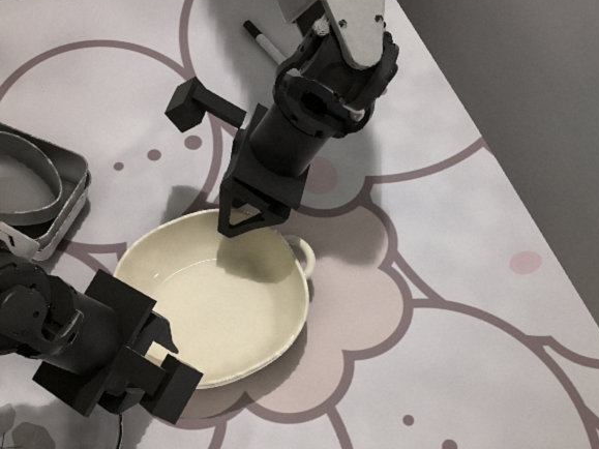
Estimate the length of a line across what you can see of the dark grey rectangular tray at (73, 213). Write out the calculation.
True size ~ 8.9 cm
Edges: (39, 260), (90, 179)
Size in pixels = sqrt((90 - 39)**2 + (260 - 179)**2) = 96 px
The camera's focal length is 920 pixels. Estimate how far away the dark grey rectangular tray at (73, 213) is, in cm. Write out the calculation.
Distance = focal length * true size / size in pixels = 920 * 8.9 / 96 = 85.3 cm
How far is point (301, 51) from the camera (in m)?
0.742
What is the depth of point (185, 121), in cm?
79.1
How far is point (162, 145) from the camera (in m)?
0.965
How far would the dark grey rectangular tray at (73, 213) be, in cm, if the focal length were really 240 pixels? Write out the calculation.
Distance = focal length * true size / size in pixels = 240 * 8.9 / 96 = 22.2 cm
